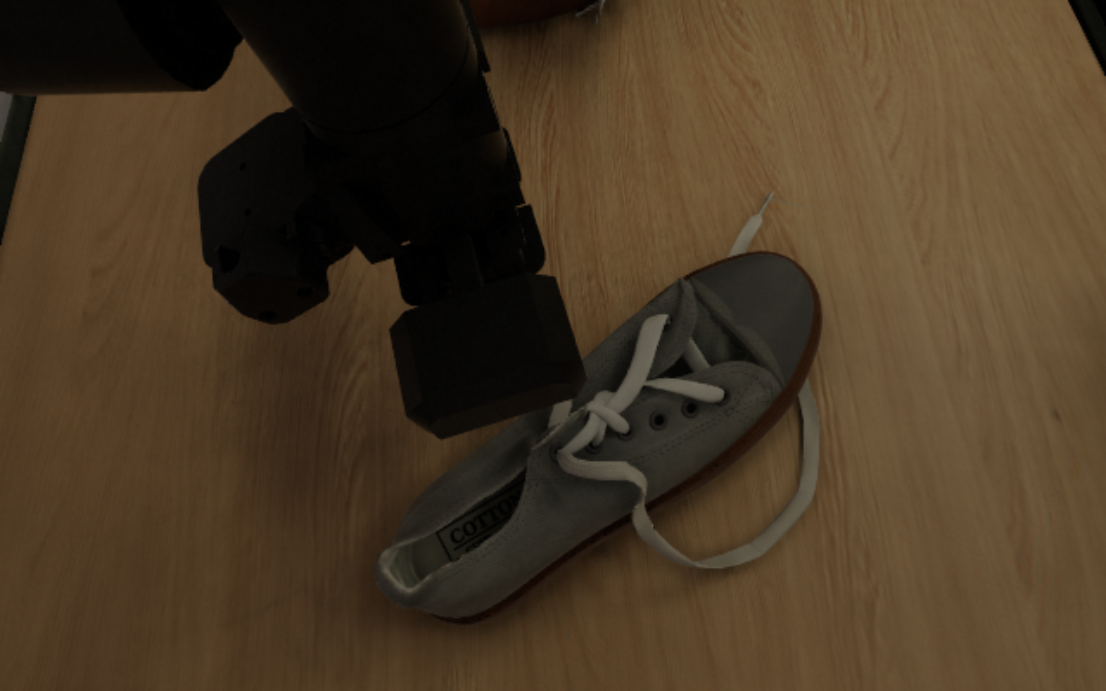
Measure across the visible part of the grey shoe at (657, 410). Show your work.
Real size ≈ 23.8 cm
Endpoints: (419, 609), (812, 281)
Size in the image = √((812 - 419)² + (609 - 281)²) = 512 px
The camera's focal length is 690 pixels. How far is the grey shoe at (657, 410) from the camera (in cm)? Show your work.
Distance = focal length × real size / size in the image = 690 × 23.8 / 512 = 32.1 cm
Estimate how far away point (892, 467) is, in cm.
34.5
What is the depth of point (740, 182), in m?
0.414
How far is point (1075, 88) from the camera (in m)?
0.411
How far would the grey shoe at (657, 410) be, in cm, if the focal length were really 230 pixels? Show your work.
Distance = focal length × real size / size in the image = 230 × 23.8 / 512 = 10.7 cm
